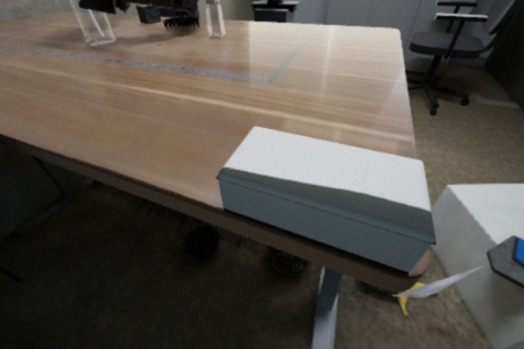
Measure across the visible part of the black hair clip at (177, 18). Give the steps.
Real span ~ 10.8 cm
Endpoints: (163, 20), (197, 17)
Span in the image = sqrt((197 - 163)**2 + (20 - 17)**2) = 34 px
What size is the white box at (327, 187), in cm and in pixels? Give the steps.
Real span ~ 13.9 cm
Endpoints: (232, 154), (433, 224)
Span in the image = sqrt((433 - 232)**2 + (224 - 154)**2) = 213 px
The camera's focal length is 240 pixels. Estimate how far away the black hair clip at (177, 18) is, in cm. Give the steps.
Depth = focal length * real span / span in the image = 240 * 10.8 / 34 = 76.2 cm
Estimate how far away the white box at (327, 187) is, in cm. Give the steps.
Depth = focal length * real span / span in the image = 240 * 13.9 / 213 = 15.7 cm
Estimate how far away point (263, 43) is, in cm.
60.1
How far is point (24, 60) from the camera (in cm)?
56.3
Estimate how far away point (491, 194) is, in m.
0.909
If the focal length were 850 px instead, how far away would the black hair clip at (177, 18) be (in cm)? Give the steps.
Depth = focal length * real span / span in the image = 850 * 10.8 / 34 = 270.0 cm
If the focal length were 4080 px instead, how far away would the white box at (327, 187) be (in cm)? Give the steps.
Depth = focal length * real span / span in the image = 4080 * 13.9 / 213 = 266.3 cm
